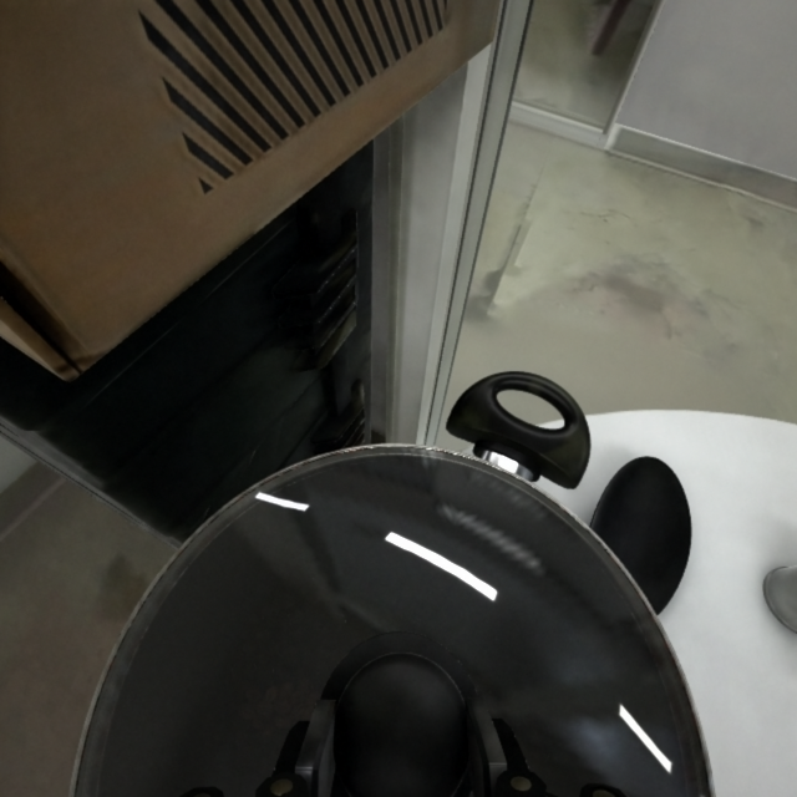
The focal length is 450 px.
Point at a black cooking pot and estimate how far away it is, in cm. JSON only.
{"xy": [548, 455], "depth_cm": 25.2}
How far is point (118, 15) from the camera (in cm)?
11.7
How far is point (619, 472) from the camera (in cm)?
31.9
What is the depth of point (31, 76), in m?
0.108
